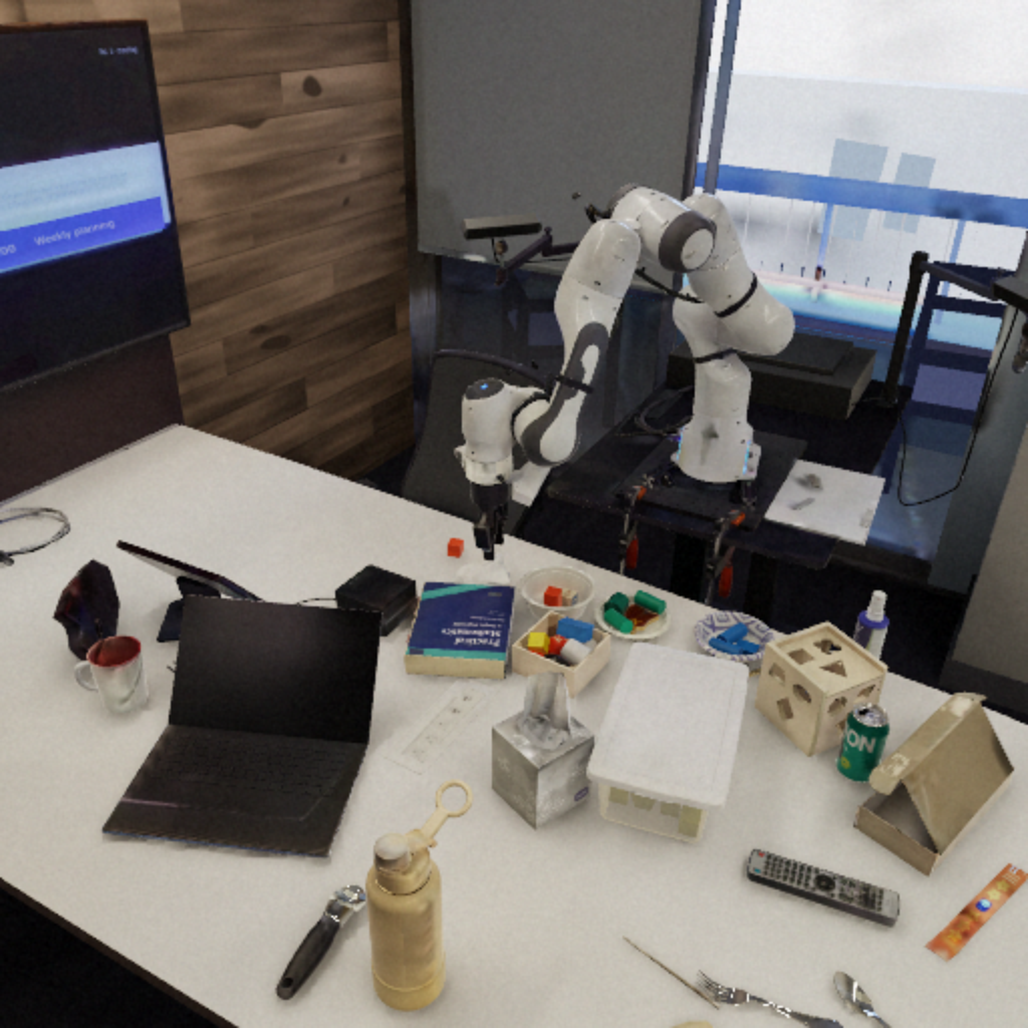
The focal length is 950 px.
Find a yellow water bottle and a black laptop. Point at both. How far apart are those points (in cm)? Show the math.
Yellow water bottle: pixel (420, 952), depth ≈ 113.0 cm
Black laptop: pixel (268, 774), depth ≈ 150.1 cm
Difference across the image ≈ 29.8 cm
Depth difference = 150.1 - 113.0 = 37.1 cm
Distance = √(difference across the image² + depth difference²) = √(29.8² + 37.1²) = 47.6 cm
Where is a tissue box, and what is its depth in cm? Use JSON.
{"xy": [539, 776], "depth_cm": 137.3}
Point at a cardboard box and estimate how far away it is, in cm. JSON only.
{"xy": [932, 806], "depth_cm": 136.9}
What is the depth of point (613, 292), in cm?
159.3
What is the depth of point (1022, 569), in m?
2.617
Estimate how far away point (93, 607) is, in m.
1.735
